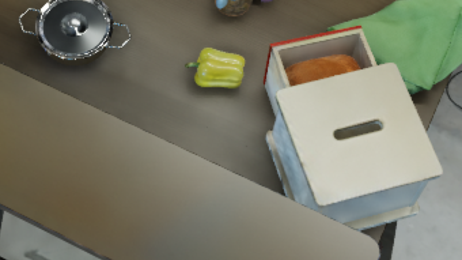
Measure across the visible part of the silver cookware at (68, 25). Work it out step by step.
Physical span ≈ 9.0 cm
Endpoints: (39, 25), (109, 25)
Span in pixels = 109 − 39 = 70 px
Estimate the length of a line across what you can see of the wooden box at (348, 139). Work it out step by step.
Physical span ≈ 23.9 cm
Endpoints: (311, 35), (379, 225)
Span in pixels = √((379 − 311)² + (225 − 35)²) = 202 px
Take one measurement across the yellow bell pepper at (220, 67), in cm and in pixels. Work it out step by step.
Physical span ≈ 7.3 cm
Endpoints: (185, 66), (243, 69)
Span in pixels = √((243 − 185)² + (69 − 66)²) = 58 px
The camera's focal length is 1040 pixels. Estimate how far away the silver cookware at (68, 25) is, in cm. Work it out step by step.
Depth = focal length × physical span / span in pixels = 1040 × 9.0 / 70 = 133.7 cm
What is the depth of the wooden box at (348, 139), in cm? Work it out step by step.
Depth = focal length × physical span / span in pixels = 1040 × 23.9 / 202 = 123.0 cm
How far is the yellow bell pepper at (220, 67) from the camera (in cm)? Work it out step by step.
Depth = focal length × physical span / span in pixels = 1040 × 7.3 / 58 = 130.9 cm
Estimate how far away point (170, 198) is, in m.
1.116
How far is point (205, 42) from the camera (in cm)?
135.3
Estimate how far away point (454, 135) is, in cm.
205.7
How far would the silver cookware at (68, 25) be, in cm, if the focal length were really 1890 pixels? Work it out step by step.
Depth = focal length × physical span / span in pixels = 1890 × 9.0 / 70 = 243.0 cm
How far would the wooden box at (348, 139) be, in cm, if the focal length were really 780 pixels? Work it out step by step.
Depth = focal length × physical span / span in pixels = 780 × 23.9 / 202 = 92.3 cm
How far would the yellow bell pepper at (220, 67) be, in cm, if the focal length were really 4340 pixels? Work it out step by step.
Depth = focal length × physical span / span in pixels = 4340 × 7.3 / 58 = 546.2 cm
